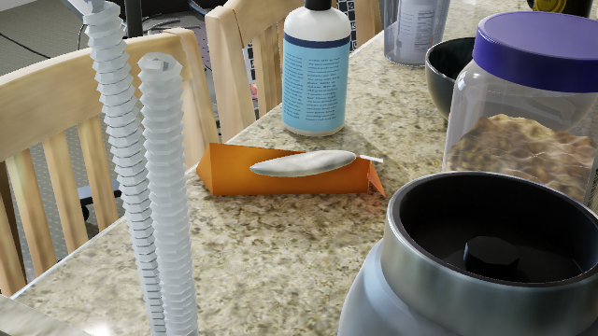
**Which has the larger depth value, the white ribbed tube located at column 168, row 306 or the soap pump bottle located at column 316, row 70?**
The soap pump bottle.

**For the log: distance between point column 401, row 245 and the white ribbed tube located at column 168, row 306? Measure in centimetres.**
15.0 centimetres.

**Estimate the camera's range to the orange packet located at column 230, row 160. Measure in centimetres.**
62.1 centimetres.

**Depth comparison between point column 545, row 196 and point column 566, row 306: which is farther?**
Point column 545, row 196.

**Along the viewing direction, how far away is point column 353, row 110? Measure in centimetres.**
81.5 centimetres.

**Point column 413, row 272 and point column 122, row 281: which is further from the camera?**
Point column 122, row 281.

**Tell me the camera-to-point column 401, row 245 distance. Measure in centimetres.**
38.9 centimetres.

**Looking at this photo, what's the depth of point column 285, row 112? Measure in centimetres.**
75.5 centimetres.

